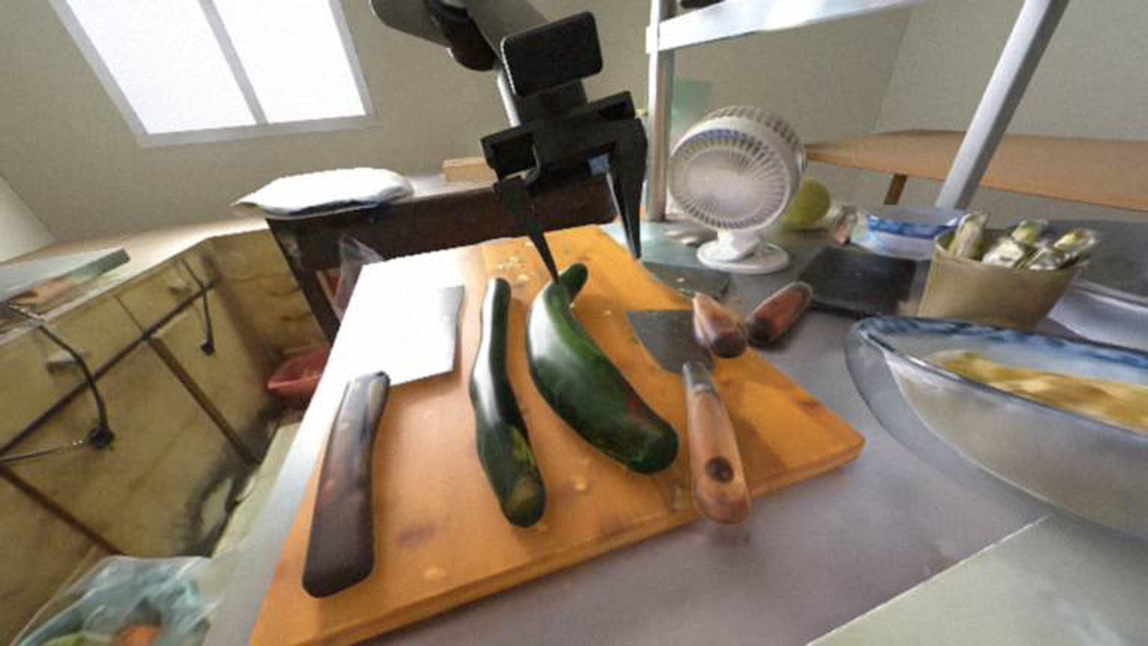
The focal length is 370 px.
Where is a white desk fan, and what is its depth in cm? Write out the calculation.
Location: (745, 171)
Edges: (716, 268), (748, 106)
Size in the image = sqrt((748 - 716)^2 + (268 - 106)^2) = 165 px
True size: about 18.4 cm
Depth = focal length * true size / size in the image = 370 * 18.4 / 165 = 41.3 cm
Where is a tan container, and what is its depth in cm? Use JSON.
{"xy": [951, 277], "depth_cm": 28.3}
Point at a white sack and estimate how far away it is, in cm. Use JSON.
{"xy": [371, 189], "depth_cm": 107.9}
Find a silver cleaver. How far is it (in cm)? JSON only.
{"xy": [386, 362], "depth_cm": 31.2}
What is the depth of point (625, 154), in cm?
23.3
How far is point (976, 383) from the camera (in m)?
0.154
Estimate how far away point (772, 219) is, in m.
0.431
